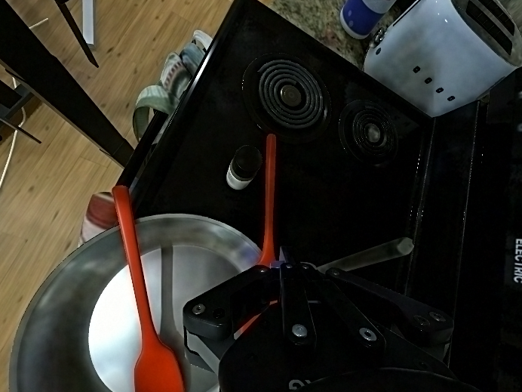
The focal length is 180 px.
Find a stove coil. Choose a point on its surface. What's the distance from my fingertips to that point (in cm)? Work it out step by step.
Where the fingertips would meet: at (285, 256), depth ≈ 17.0 cm
Stove coil: at (381, 118), depth ≈ 43.4 cm
Forward = object depth − fingertip depth = 43.4 − 17.0 = 26.4 cm
Right of the fingertips ≈ 27.6 cm
Down from the fingertips ≈ -27.1 cm
Total distance = √(forward² + right² + down²) = √(26.4² + 27.6² + (-27.1)²) = 46.8 cm
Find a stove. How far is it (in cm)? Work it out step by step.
Pixel: (253, 103)
Edge pixels: (250, 63), (322, 134)
Apparent span = √((322 − 250)² + (134 − 63)²) = 101 px
True span ≈ 20.6 cm
Distance = focal length × true span / apparent span = 180 × 20.6 / 101 = 36.7 cm
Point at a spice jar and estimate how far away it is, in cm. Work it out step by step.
Pixel: (240, 169)
Edge pixels: (230, 161), (256, 174)
Apparent span = √((256 − 230)² + (174 − 161)²) = 29 px
True span ≈ 4.3 cm
Distance = focal length × true span / apparent span = 180 × 4.3 / 29 = 26.7 cm
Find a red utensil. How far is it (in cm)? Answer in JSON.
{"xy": [268, 239], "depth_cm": 26.8}
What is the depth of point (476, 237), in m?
0.319
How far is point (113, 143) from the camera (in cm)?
65.9
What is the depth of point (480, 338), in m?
0.268
